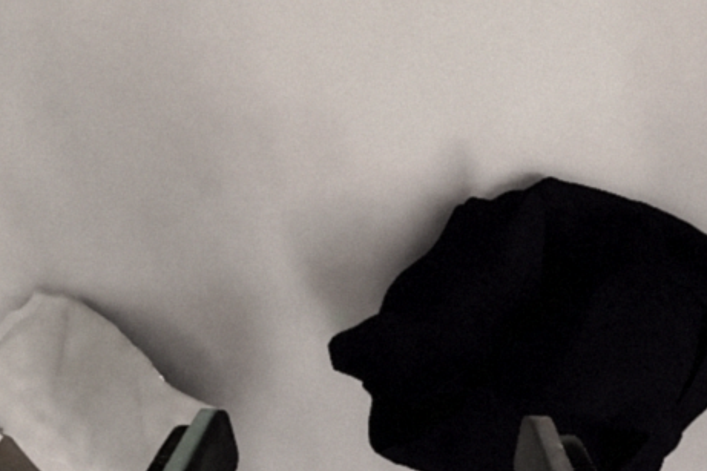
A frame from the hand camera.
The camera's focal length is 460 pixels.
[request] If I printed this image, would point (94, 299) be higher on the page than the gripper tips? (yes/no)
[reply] Yes
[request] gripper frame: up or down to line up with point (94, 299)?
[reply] Down
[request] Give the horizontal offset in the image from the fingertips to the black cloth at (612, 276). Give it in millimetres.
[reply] 95 mm right
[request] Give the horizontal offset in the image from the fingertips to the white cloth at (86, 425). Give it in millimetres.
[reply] 221 mm left
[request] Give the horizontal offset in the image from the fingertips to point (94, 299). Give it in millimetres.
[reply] 227 mm left
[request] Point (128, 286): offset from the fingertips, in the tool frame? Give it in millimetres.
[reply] 190 mm left, 40 mm down and 157 mm forward
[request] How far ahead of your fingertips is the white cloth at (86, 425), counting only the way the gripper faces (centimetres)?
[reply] 9.7 cm
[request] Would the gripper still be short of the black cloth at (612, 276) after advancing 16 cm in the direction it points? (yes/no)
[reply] No
